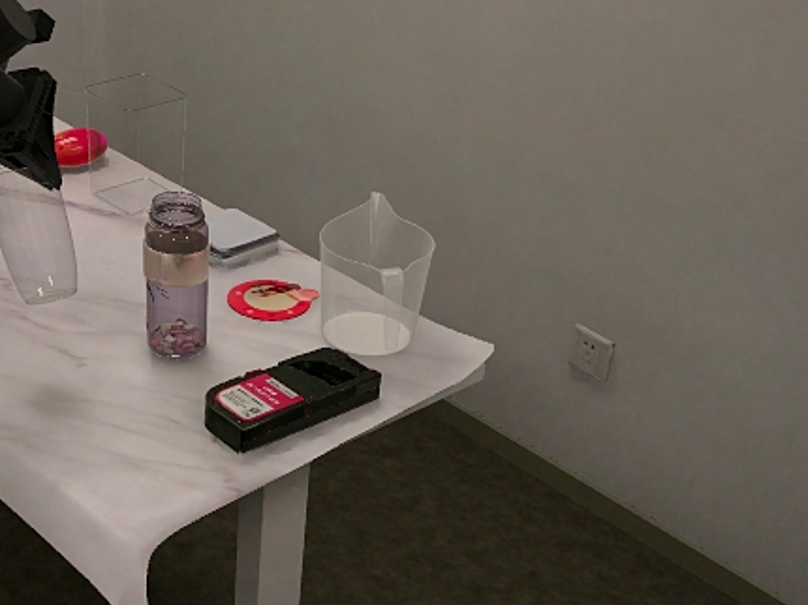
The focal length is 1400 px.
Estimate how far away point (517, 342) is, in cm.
280.3
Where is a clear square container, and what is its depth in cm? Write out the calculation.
Location: (119, 111)
Edge pixels: (88, 147), (183, 142)
Size in the image = √((183 - 88)² + (147 - 142)²) = 95 px
Real size ≈ 14.4 cm
Distance from the camera = focal length · real size / size in the image = 1400 · 14.4 / 95 = 212.2 cm
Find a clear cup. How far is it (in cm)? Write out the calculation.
Location: (40, 220)
Edge pixels: (15, 169), (53, 302)
Size in the image = √((53 - 15)² + (302 - 169)²) = 138 px
Real size ≈ 15.7 cm
Distance from the camera = focal length · real size / size in the image = 1400 · 15.7 / 138 = 159.3 cm
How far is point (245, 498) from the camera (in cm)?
182.0
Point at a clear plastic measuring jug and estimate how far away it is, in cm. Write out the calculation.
Location: (376, 290)
Edge pixels: (321, 273), (428, 273)
Size in the image = 428 - 321 = 107 px
Real size ≈ 13.6 cm
Distance from the camera = focal length · real size / size in the image = 1400 · 13.6 / 107 = 177.9 cm
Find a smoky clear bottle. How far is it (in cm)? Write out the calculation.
Location: (181, 316)
Edge pixels: (176, 191), (176, 358)
Size in the image = 358 - 191 = 167 px
Real size ≈ 20.8 cm
Distance from the camera = focal length · real size / size in the image = 1400 · 20.8 / 167 = 174.4 cm
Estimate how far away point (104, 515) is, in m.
1.51
